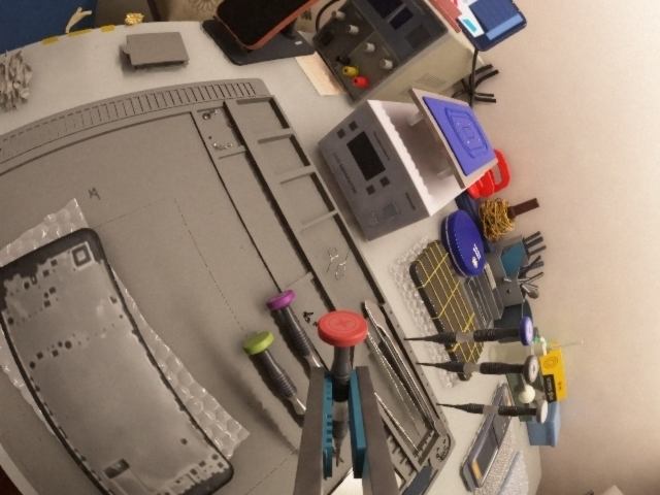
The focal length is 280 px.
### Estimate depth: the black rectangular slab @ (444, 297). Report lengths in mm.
283

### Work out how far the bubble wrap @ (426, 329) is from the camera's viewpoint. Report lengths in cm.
27

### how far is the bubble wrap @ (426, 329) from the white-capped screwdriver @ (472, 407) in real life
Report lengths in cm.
9

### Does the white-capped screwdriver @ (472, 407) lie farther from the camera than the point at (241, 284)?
Yes.

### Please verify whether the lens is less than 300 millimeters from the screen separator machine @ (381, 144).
Yes.

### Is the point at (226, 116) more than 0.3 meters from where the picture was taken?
No.

